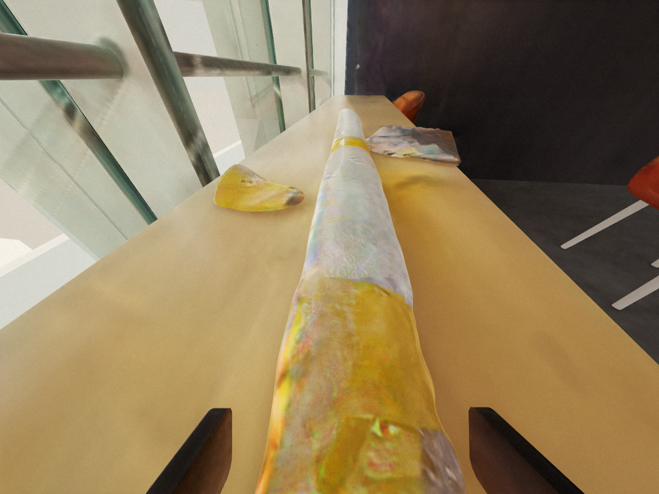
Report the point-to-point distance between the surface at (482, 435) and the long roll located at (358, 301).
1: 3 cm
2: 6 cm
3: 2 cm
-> 2
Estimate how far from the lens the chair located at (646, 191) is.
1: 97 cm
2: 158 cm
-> 1
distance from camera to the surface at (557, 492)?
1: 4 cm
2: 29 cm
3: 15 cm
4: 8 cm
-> 1
